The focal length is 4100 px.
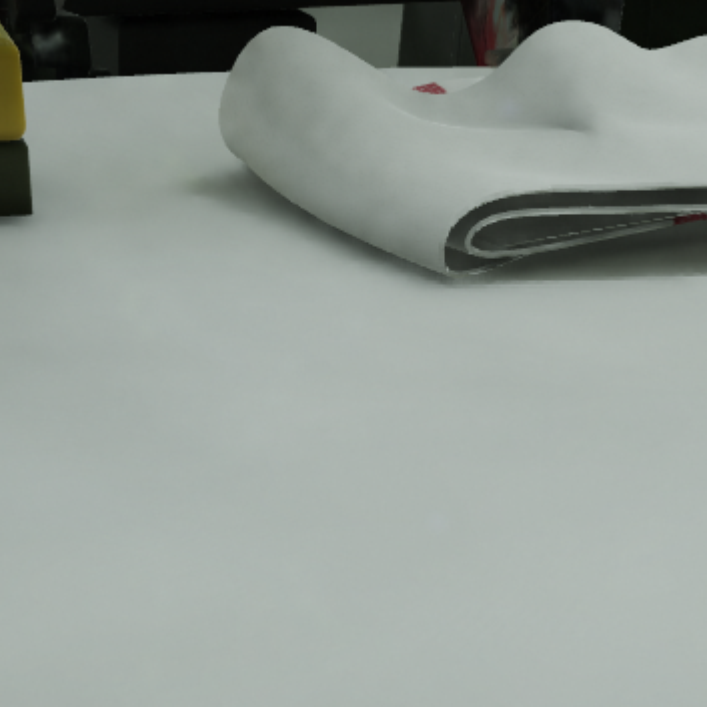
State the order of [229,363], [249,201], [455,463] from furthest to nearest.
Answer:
[249,201] > [229,363] > [455,463]

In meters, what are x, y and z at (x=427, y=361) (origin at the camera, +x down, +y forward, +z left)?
(0.002, 1.031, -0.019)

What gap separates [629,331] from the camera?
106.5 centimetres

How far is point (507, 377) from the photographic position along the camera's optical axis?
1.017 meters

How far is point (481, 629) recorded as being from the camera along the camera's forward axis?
0.820m

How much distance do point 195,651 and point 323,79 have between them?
43.3 cm

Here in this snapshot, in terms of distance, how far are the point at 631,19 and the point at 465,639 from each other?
2340mm

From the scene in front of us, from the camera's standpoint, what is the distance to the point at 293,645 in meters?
0.808

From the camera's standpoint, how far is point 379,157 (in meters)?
1.163

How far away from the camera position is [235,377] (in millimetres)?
1012

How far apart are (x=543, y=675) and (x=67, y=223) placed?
419mm

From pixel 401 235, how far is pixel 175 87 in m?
0.279

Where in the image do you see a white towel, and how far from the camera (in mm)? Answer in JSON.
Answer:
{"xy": [597, 159], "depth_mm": 1164}

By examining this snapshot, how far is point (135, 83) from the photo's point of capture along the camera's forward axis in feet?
4.592

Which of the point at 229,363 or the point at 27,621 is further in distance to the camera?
the point at 229,363

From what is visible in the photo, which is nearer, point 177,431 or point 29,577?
point 29,577

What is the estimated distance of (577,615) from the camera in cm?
83.0

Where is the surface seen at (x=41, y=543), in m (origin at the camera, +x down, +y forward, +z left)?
(0.040, 0.873, 0.066)
